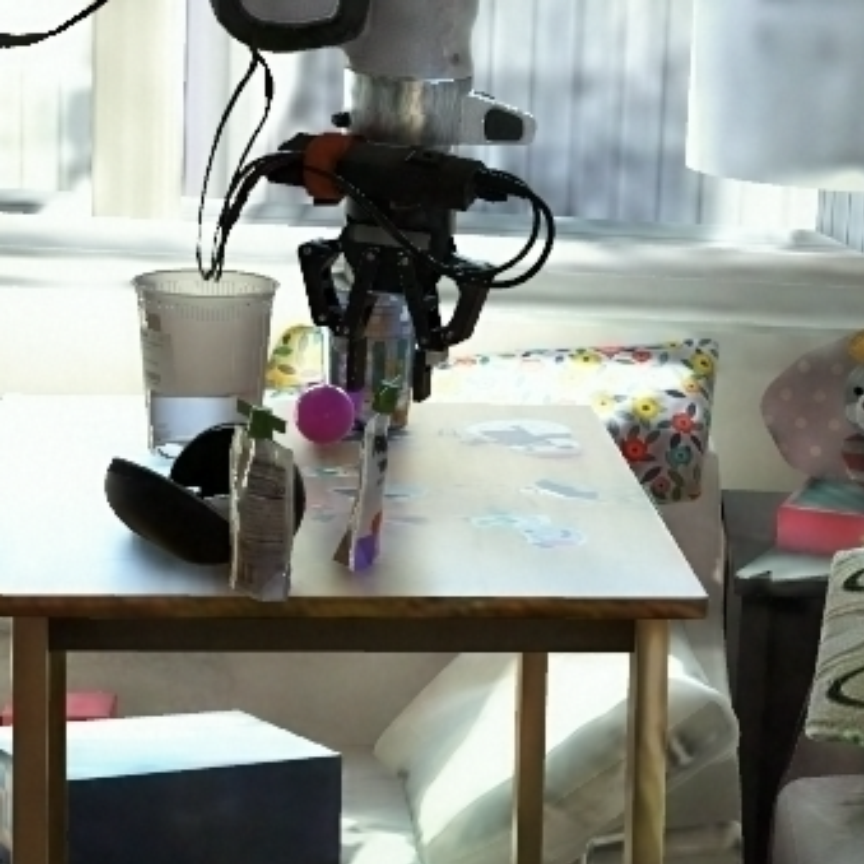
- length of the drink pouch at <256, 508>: 11 centimeters.
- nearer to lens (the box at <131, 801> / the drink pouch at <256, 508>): The drink pouch.
